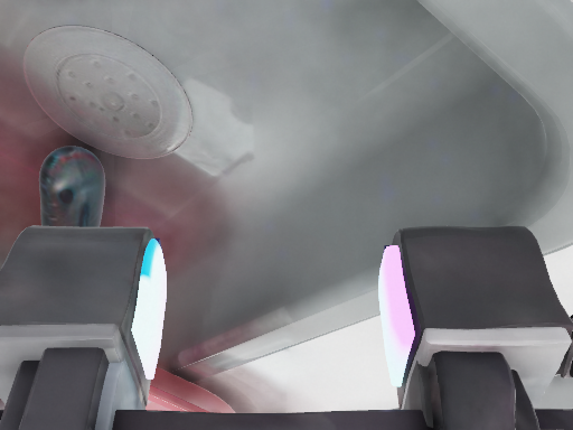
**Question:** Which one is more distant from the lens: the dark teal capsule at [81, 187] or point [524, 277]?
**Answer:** The dark teal capsule at [81, 187]

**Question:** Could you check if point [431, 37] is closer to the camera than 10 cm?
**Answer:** No

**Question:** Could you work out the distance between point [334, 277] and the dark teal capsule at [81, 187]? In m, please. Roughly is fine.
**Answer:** 0.11 m

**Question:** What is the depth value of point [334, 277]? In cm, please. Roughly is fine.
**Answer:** 19 cm

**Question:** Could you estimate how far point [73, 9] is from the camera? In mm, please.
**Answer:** 201 mm

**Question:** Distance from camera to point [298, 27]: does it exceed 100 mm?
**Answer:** Yes

